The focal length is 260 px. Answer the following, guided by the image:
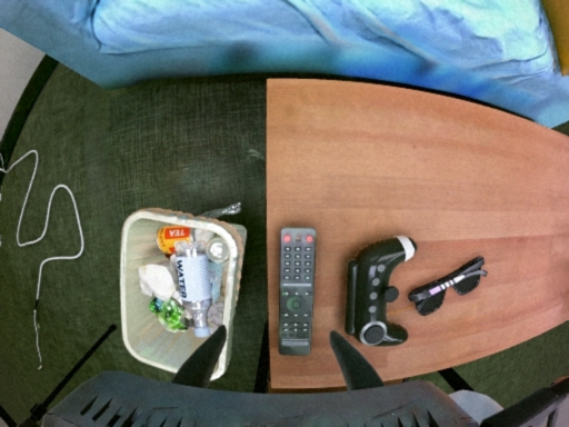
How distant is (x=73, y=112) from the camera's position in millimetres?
772

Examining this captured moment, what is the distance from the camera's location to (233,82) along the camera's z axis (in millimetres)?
769

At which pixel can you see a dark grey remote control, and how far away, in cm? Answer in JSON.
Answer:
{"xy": [301, 317], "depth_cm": 31.5}

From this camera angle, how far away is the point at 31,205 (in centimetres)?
79.0

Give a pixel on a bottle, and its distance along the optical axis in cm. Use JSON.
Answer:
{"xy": [196, 280], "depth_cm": 46.0}

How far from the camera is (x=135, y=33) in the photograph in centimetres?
40.9

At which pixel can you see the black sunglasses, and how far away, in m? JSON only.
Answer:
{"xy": [433, 297], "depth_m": 0.327}

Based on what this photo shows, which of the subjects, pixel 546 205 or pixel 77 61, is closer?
pixel 546 205

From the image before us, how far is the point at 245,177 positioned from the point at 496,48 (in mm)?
804

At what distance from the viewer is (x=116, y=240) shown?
0.793 meters

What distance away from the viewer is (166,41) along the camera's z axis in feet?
1.521

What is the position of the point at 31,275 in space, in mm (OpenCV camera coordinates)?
(-1231, 300, 805)

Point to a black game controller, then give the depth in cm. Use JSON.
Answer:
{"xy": [361, 293], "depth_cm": 30.2}

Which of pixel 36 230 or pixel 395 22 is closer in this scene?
pixel 395 22

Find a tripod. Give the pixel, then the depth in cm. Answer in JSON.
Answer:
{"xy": [60, 385], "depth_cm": 45.2}

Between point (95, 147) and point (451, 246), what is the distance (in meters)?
1.110

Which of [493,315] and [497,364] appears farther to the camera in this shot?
[497,364]

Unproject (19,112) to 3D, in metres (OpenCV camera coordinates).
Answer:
(-1.278, -0.485, 0.705)

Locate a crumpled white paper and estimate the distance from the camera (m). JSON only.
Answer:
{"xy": [156, 277], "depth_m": 0.462}

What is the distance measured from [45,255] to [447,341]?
1.425m

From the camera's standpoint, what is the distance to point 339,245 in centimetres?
32.8

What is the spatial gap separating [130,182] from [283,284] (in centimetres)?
73.8

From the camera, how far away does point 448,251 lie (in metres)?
0.328
